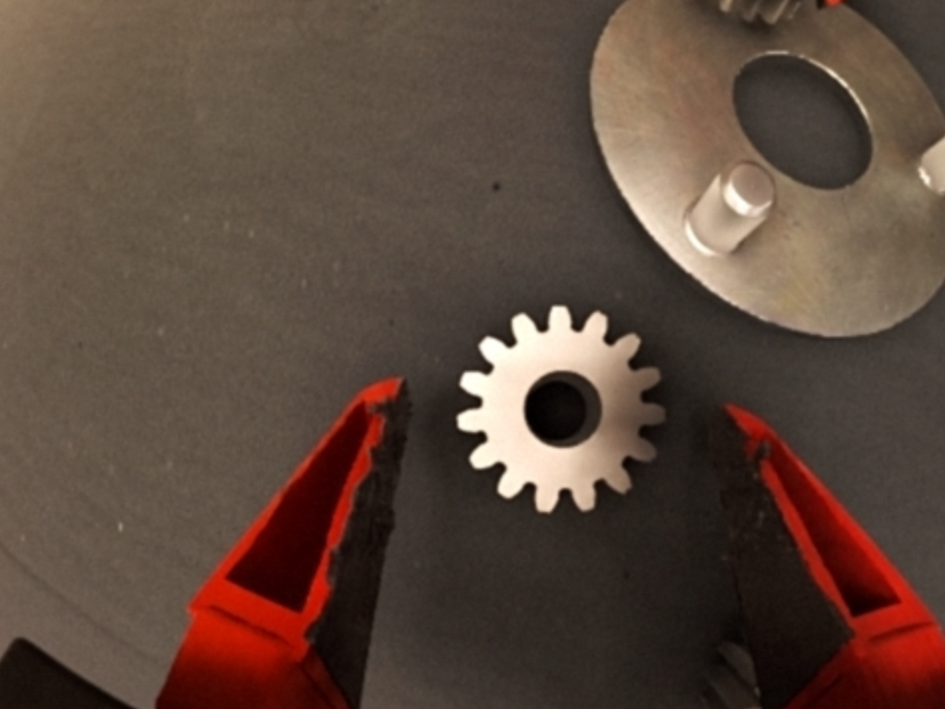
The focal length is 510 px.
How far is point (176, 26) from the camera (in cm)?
15.5
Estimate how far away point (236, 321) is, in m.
0.127
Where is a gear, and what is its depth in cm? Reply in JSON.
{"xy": [607, 437], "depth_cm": 9.8}
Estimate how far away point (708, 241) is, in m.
0.122
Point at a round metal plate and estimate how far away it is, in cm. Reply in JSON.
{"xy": [884, 237], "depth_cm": 12.9}
